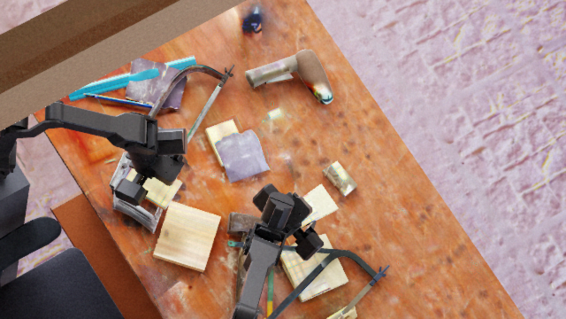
Tell me if the blue ruler at pixel (125, 79) is nearer to the camera than 200 centimeters. Format: JSON
=> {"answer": false}
The worn purple sandpaper at pixel (152, 89) is less than 880 centimeters from camera, true? Format: JSON
=> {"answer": true}
If I'm looking through this camera, how far away is the square pale wood board at pixel (189, 247)? [cm] Format: JSON
=> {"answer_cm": 342}
Find the distance between the grey metal hacksaw at pixel (206, 68) and the camera. [cm] Format: JSON
=> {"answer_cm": 357}
How far back from the lens is the point at (555, 65)? [cm] Format: JSON
=> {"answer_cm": 477}
Which object lies further away from the lens, the point at (374, 147) or the point at (557, 210)? Format: JSON
=> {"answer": "point at (557, 210)"}
If you measured straight from the point at (499, 286) to the worn purple sandpaper at pixel (152, 89) with a ruler, what would you get? [cm] Format: JSON
=> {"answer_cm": 94}
Tell me the distance from the viewpoint to the point at (195, 293). [cm] Format: JSON
=> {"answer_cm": 340}
